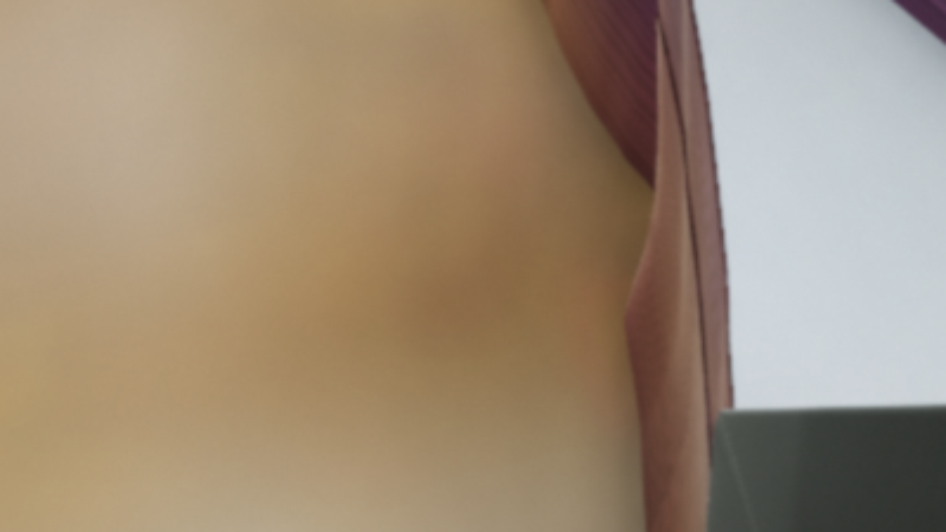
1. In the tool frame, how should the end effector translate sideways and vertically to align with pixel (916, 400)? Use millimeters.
73 mm to the right, 18 mm down
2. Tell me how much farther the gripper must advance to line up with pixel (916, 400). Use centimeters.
6.8 cm
